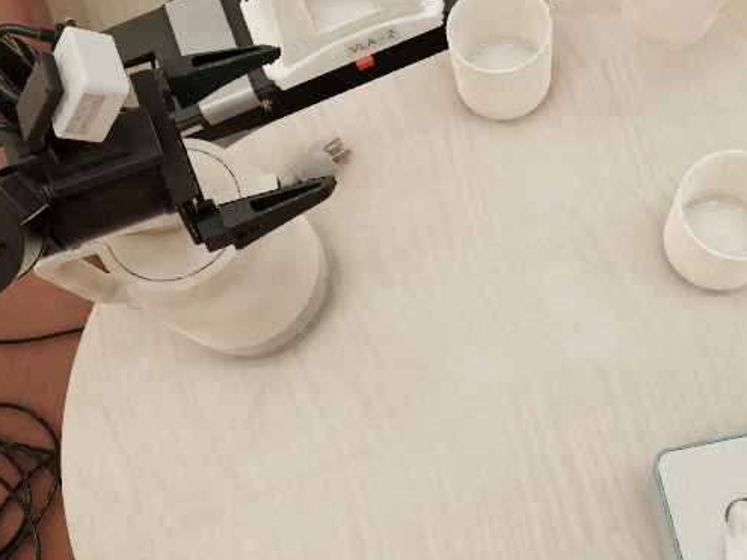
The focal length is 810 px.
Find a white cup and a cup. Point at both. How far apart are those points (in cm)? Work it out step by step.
White cup: at (501, 85), depth ≈ 70.5 cm
Cup: at (678, 12), depth ≈ 57.4 cm
Gap in the image plane ≈ 11.8 cm
Depth gap = 70.5 − 57.4 = 13.1 cm
Distance = √(gap in the image plane² + depth gap²) = √(11.8² + 13.1²) = 17.6 cm
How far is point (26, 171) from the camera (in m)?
0.45
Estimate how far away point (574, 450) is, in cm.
66.7
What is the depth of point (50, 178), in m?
0.44
